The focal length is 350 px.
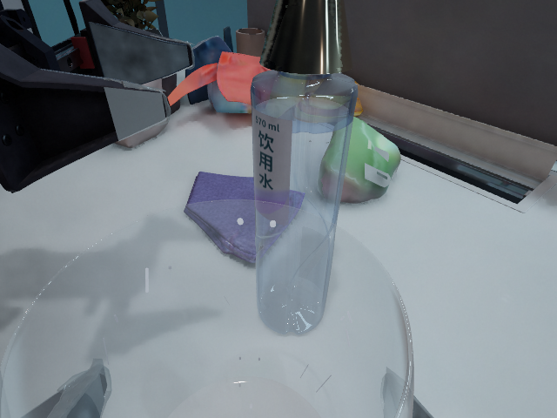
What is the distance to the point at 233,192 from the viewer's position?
0.454 m

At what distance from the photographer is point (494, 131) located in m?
0.548

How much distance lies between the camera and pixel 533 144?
513 millimetres

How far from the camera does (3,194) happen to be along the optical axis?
1.526 feet

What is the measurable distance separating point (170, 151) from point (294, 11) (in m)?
0.446

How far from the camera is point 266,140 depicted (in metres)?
0.201

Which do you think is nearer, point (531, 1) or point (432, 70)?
point (531, 1)

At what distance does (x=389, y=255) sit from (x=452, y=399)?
15.3 centimetres

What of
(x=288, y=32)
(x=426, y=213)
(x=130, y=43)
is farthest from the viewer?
(x=426, y=213)

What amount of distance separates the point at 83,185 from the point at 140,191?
8.3 cm

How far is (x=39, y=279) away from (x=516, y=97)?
2.204 ft

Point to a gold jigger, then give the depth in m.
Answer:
[291, 43], 0.174 m

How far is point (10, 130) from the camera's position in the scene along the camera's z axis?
15.5cm

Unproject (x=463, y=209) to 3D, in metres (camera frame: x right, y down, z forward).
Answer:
(0.240, 0.001, 0.457)

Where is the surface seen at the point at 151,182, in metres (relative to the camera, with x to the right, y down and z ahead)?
(-0.179, -0.037, 0.496)

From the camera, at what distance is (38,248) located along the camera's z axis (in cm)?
38.3

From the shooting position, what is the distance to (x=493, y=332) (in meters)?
0.308

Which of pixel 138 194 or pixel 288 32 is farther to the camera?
pixel 138 194
